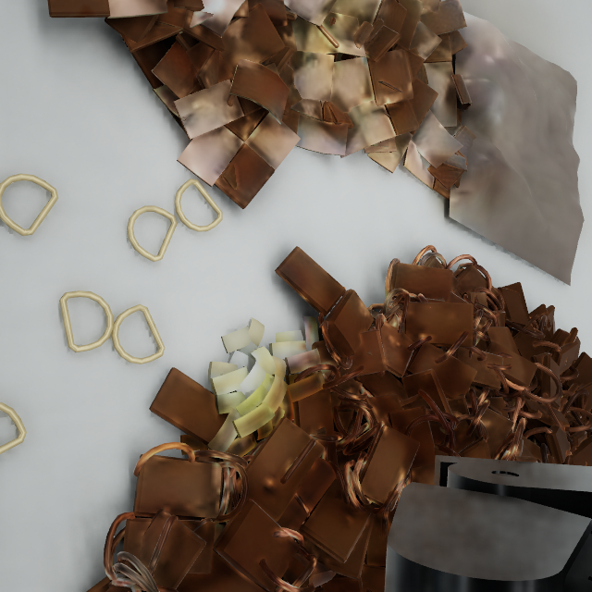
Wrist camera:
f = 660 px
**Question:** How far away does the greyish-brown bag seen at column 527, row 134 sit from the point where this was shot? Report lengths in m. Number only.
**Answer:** 0.401

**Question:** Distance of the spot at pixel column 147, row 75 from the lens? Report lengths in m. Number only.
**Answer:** 0.260

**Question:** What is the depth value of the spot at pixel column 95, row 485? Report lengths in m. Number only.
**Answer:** 0.225

